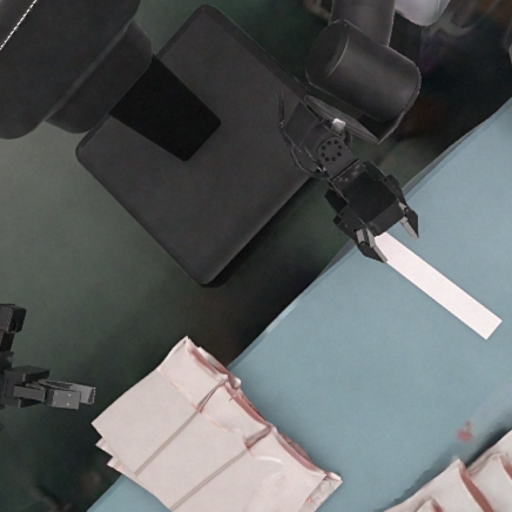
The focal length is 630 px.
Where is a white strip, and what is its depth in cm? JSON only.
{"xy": [466, 314], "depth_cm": 92.4}
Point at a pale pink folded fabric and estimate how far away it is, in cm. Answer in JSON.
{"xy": [194, 466], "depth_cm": 94.5}
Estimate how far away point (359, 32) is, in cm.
69.6
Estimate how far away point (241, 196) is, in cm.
164.5
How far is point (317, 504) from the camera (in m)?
0.953
